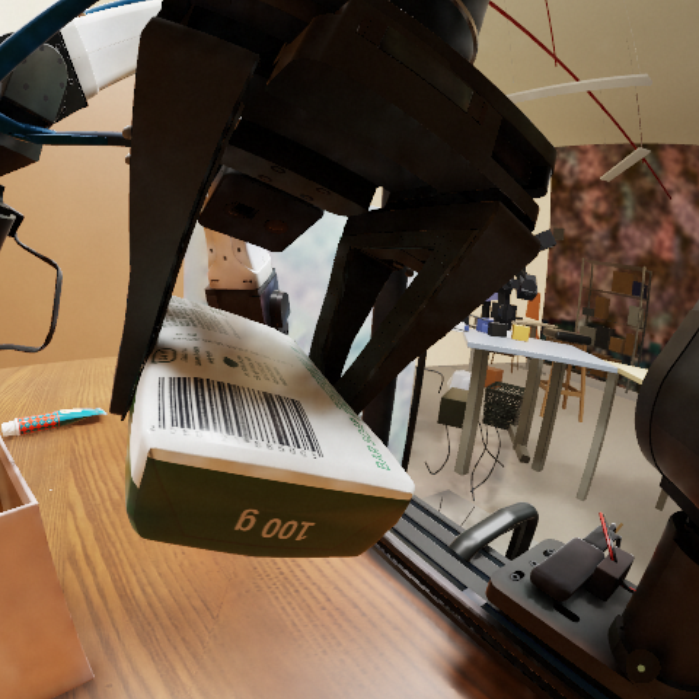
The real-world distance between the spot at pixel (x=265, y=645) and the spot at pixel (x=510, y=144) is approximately 9 inches.
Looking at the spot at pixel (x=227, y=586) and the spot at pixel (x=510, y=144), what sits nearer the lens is the spot at pixel (x=510, y=144).
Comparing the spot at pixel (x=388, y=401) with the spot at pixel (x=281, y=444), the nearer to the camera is the spot at pixel (x=281, y=444).
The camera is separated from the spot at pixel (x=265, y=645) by 7 inches.
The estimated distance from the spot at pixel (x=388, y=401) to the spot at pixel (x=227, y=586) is 7 inches.
